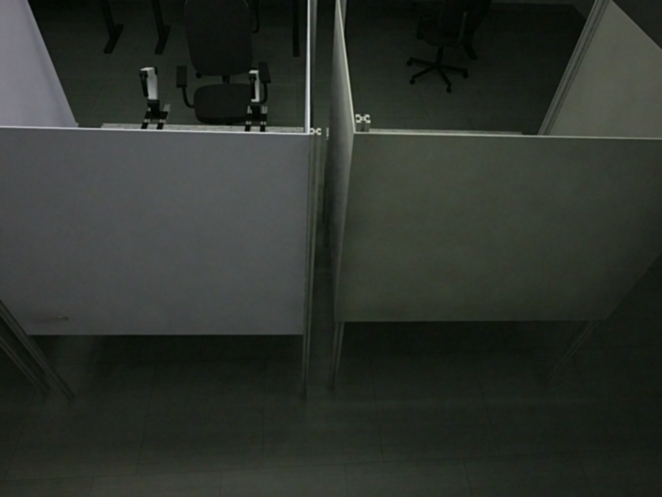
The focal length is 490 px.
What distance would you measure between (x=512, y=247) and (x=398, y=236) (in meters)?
0.446

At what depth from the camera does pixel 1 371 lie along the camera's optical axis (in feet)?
8.796

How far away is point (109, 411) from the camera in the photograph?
256.4 cm

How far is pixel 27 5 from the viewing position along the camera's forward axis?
84.28 inches

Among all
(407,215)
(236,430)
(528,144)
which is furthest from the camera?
(236,430)

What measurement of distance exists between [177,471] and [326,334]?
3.508 ft

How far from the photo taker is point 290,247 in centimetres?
178.9

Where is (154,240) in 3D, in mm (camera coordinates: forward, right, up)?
(1742, -620, 26)

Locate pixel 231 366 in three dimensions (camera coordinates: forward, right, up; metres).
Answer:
(2.771, -0.555, -0.659)

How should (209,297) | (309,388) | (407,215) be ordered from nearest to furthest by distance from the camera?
1. (407,215)
2. (209,297)
3. (309,388)

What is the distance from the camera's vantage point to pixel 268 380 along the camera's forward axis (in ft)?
8.939

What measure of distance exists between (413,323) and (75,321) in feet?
6.050

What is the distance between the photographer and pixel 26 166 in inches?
58.46

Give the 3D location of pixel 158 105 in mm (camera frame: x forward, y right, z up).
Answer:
(2966, -1034, 857)

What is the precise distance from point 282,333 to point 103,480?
1127 mm

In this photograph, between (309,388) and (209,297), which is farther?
(309,388)

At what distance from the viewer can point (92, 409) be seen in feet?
8.426

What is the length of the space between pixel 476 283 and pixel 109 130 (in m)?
1.445

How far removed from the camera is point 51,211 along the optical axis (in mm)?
1622

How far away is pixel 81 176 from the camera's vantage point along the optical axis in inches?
59.76

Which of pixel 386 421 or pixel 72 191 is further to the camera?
pixel 386 421

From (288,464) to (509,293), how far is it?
4.402ft

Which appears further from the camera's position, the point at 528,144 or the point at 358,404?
the point at 358,404
